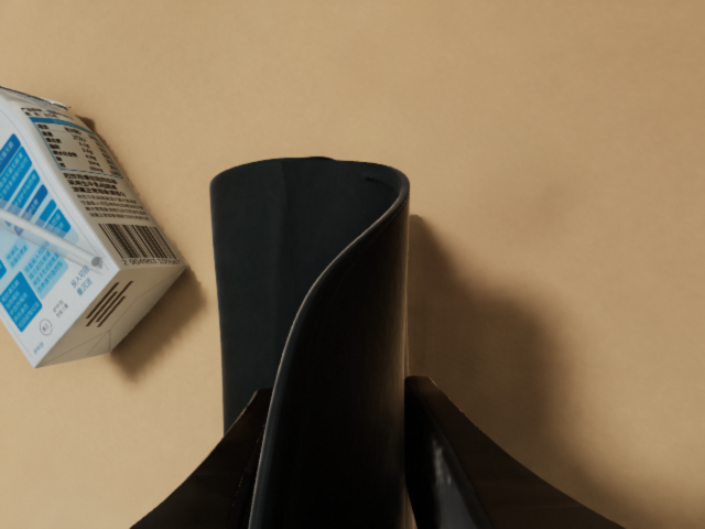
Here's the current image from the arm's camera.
How far must the jaws travel forward to reach the level of the point at (217, 40)?
=> 0.134 meters.
offset fingertips→the point at (308, 123), gripper frame, all three axes
=> Left 0.010 meters, up 0.057 meters, forward 0.108 meters.
Are the gripper and the point at (624, 403) aligned to within 0.043 meters?
=> No.
